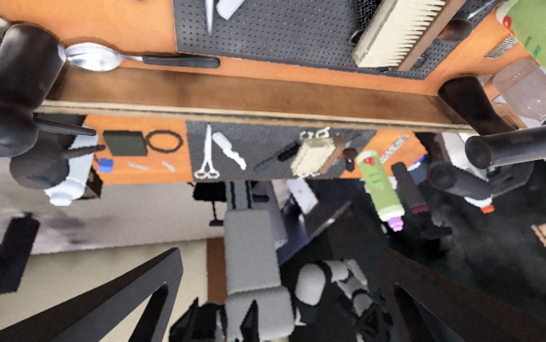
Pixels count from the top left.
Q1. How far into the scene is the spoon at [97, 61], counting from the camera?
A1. ~31.4 cm.

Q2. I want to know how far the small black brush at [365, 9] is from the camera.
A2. ~28.6 cm.

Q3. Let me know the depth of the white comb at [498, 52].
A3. ~40.3 cm.

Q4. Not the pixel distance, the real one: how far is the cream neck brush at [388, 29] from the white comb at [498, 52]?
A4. ~27.4 cm.

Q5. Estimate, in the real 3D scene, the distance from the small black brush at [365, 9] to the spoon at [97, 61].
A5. ~34.4 cm.

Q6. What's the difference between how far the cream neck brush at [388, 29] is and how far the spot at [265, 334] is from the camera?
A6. ~5.7 cm.

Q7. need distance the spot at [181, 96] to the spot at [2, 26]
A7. ~18.8 cm.

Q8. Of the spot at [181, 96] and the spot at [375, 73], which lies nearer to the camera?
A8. The spot at [181, 96].

